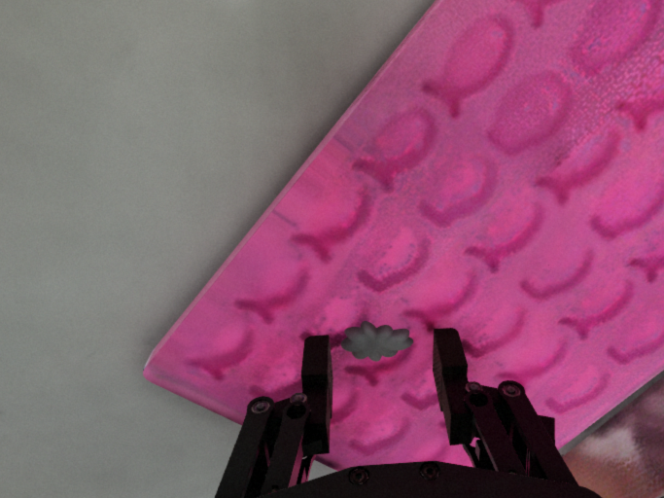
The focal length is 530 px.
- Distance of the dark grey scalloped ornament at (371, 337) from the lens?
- 17.6 cm
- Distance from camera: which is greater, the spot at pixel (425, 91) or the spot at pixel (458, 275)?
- the spot at pixel (458, 275)
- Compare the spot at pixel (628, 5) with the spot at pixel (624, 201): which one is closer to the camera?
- the spot at pixel (628, 5)
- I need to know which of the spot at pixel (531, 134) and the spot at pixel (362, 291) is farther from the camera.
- the spot at pixel (362, 291)
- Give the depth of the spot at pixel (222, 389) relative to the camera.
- 19.3 cm
